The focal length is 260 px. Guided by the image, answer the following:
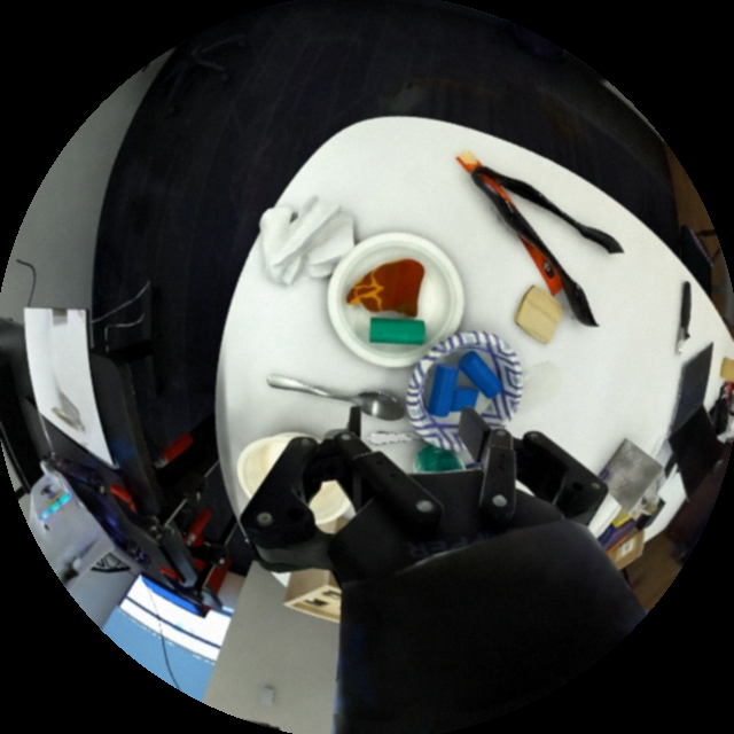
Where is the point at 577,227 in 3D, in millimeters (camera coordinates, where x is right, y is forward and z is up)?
(298, 240, 197)

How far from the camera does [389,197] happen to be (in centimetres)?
25.7

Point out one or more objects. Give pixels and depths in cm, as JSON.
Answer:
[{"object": "grey tissue box", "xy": [629, 471], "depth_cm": 30.2}, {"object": "wooden square", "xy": [543, 326], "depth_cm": 28.8}, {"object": "toy steak", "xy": [401, 287], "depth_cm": 27.2}, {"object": "green cylinder", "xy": [414, 328], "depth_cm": 27.0}, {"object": "blue cylinder", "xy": [450, 372], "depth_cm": 28.1}, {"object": "white rectangular sheet", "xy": [76, 397], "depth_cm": 17.2}]

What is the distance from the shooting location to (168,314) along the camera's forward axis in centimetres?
102.9

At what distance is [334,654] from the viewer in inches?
32.73

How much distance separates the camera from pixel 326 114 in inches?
30.10

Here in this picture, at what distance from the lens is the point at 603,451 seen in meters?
0.36

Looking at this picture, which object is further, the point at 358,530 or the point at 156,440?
the point at 156,440

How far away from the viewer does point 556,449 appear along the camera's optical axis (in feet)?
0.32

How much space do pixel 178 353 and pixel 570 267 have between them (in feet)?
4.95

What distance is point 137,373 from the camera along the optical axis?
1.12m

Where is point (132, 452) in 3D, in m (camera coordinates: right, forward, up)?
(-0.263, 0.192, -0.096)

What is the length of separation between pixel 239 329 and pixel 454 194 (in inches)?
12.59

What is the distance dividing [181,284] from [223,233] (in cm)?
33.2

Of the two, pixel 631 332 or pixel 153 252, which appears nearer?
pixel 631 332

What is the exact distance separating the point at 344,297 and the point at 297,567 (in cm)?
25.9

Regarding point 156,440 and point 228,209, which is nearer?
point 228,209

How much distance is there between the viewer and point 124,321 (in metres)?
1.03
